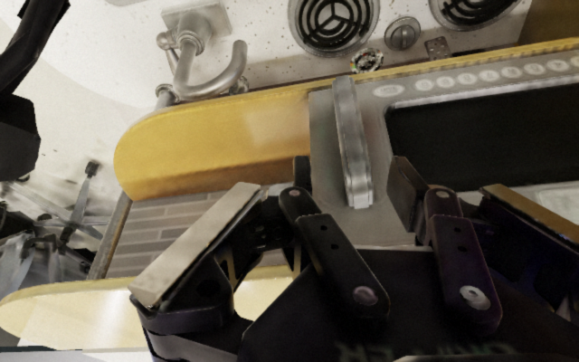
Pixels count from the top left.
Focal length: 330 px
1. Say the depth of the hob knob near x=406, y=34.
49.1cm
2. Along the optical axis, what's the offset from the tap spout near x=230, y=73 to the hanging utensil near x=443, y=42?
8.8cm
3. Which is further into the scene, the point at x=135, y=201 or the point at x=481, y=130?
The point at x=135, y=201
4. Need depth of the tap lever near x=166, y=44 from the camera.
47.3cm
